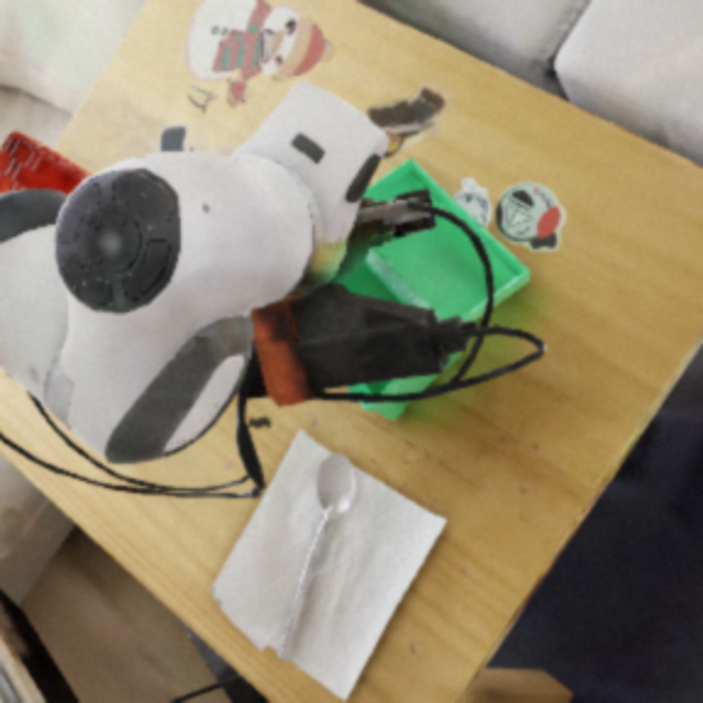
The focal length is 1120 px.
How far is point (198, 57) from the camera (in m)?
1.018
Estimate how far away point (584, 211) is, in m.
0.832
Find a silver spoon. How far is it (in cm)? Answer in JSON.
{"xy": [345, 489], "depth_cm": 85.7}
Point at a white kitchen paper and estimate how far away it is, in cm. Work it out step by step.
Position in the image: (333, 648)
Edge pixels: (302, 668), (400, 495)
Size in the image = sqrt((400 - 302)^2 + (668 - 495)^2) = 199 px
True size: about 15.0 cm
Distance = focal length * true size / size in the image = 1120 * 15.0 / 199 = 84.4 cm
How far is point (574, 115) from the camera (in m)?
0.852
